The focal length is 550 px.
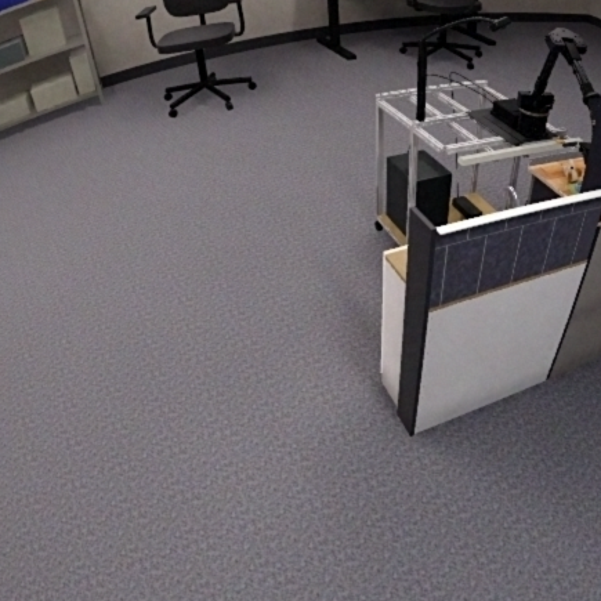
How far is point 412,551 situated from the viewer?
1.232 meters

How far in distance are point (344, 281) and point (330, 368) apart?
41.8 cm

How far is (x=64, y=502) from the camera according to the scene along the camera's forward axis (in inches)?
55.91

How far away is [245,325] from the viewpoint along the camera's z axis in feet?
6.169

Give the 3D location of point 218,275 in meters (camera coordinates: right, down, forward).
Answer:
(-0.312, -0.098, 2.098)

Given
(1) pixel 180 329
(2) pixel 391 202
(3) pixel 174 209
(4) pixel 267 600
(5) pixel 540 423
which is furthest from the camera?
(3) pixel 174 209

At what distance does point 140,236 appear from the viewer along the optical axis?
236.6 cm

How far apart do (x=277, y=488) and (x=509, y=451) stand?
0.656m

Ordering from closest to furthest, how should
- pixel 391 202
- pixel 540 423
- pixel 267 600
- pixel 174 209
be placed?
pixel 267 600 → pixel 540 423 → pixel 391 202 → pixel 174 209

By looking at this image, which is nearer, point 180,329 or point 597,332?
point 597,332

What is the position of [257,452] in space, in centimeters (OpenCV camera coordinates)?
(-12.2, 42.4, 149.6)

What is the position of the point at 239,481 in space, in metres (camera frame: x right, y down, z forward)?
(-0.169, 0.489, 1.431)

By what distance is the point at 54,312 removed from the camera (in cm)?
205.2

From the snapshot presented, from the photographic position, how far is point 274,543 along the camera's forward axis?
1.286 metres

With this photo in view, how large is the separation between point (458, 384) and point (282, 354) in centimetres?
59.7

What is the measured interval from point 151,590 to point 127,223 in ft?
5.622

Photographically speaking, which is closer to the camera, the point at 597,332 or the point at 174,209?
the point at 597,332

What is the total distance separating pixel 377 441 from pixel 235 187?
1540 mm

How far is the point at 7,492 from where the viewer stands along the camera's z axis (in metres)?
1.456

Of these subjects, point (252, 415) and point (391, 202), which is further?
point (391, 202)

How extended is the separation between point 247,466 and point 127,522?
37.3 cm

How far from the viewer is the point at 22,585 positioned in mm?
1229

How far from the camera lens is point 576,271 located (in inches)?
50.25
